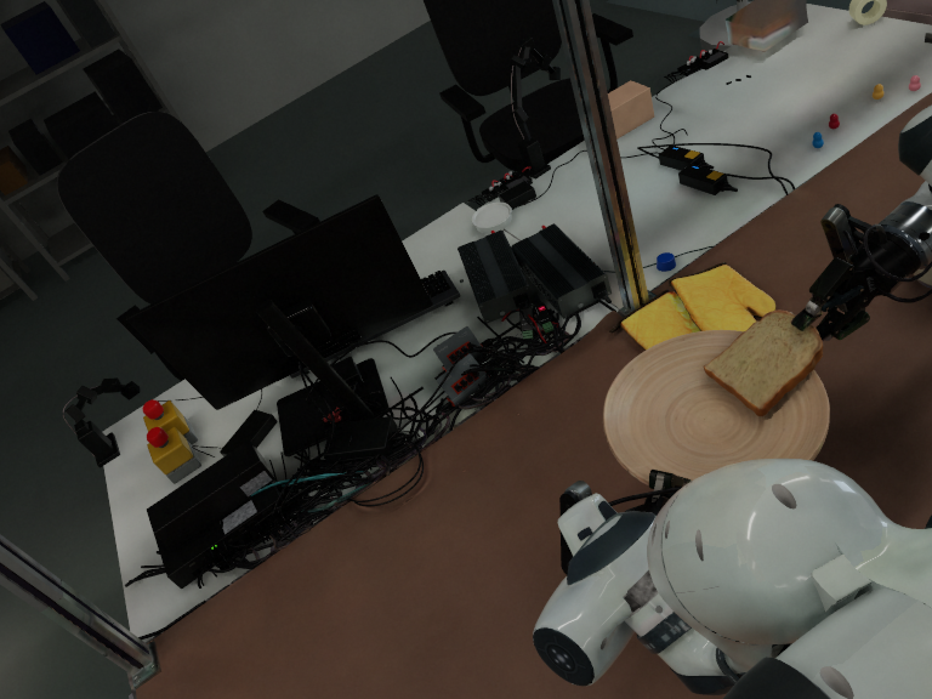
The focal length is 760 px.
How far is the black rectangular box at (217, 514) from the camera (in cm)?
143.2
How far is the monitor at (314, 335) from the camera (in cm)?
159.4
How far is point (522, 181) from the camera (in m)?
2.023
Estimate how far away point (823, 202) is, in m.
1.616
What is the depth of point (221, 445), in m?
1.716
